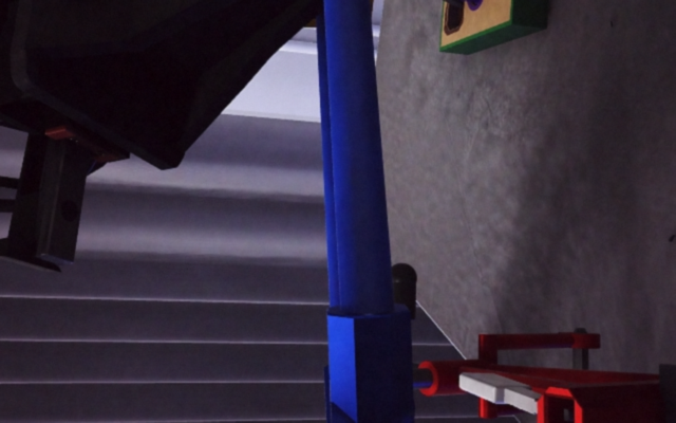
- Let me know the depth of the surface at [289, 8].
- It's about 190 mm away.
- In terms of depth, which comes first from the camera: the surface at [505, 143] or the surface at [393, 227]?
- The closer one is the surface at [505, 143].
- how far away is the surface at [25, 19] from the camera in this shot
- It's roughly 173 mm from the lens.
